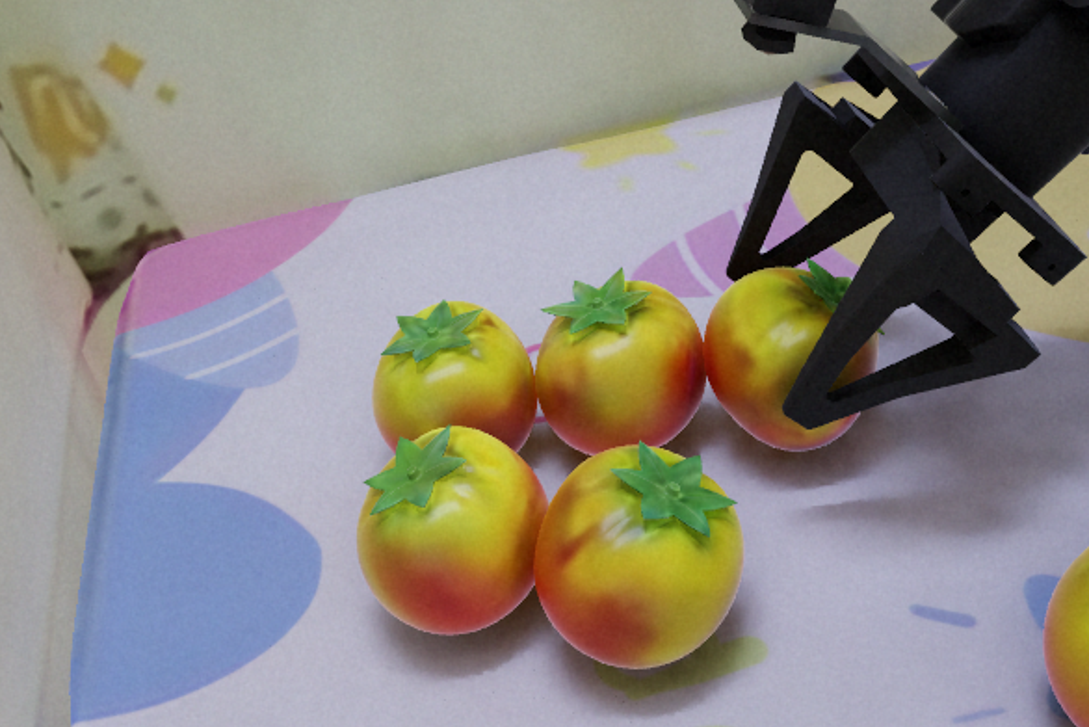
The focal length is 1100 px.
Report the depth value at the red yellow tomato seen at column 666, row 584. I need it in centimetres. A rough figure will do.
33 centimeters or so.

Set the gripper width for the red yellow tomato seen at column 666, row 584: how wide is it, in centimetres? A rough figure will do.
My estimate is 7 centimeters.

